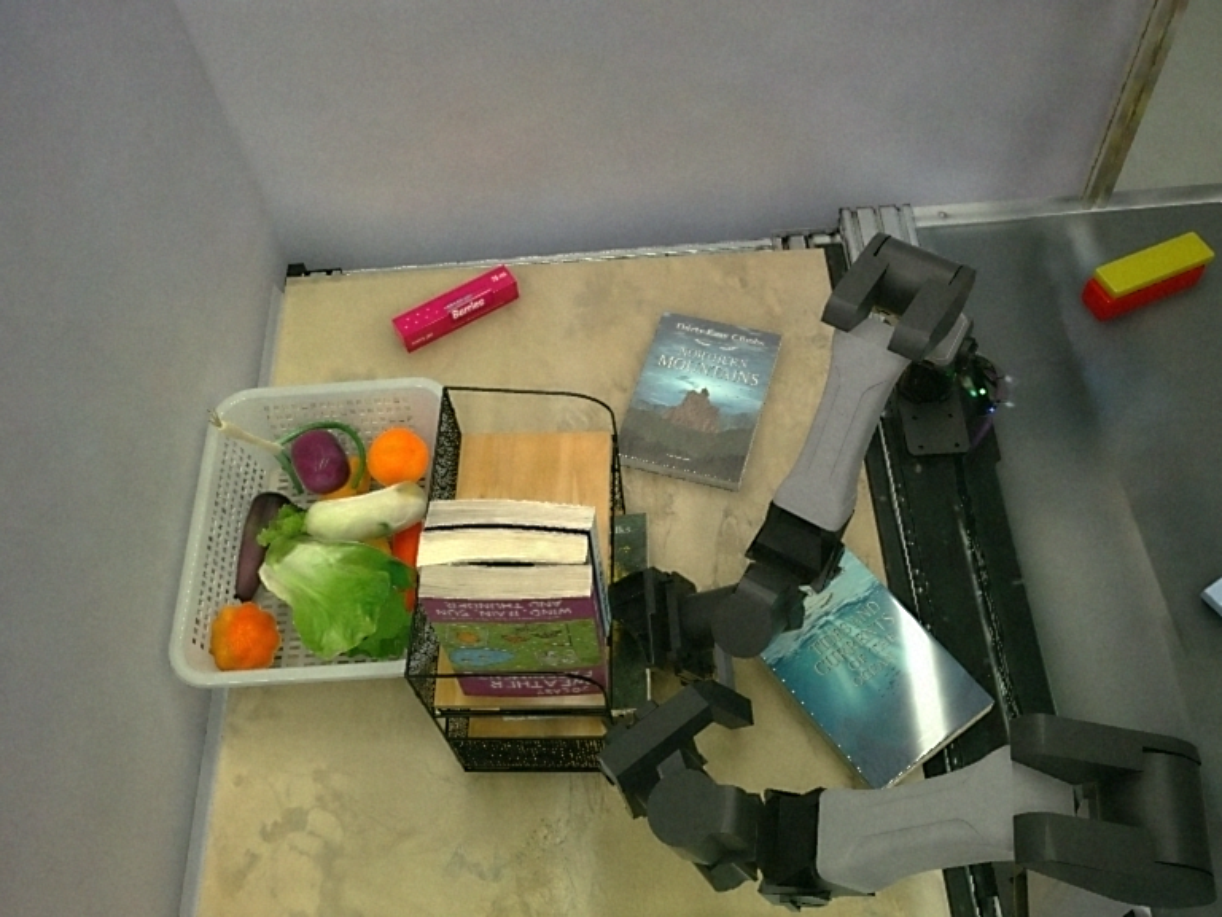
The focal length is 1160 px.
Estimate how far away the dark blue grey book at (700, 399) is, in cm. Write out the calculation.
Physical span ≈ 15.1 cm
Opposite edges: (638, 381), (760, 417)
Span in pixels = √((760 - 638)² + (417 - 381)²) = 127 px
Distance from the camera = focal length · physical span / span in pixels = 1160 · 15.1 / 127 = 137.9 cm
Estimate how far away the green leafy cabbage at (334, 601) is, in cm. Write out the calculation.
Physical span ≈ 12.5 cm
Opposite edges: (324, 658), (346, 541)
Span in pixels = √((346 - 324)² + (658 - 541)²) = 119 px
Distance from the camera = focal length · physical span / span in pixels = 1160 · 12.5 / 119 = 121.8 cm
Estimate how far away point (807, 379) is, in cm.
139.1
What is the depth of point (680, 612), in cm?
111.6
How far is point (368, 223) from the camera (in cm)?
152.5
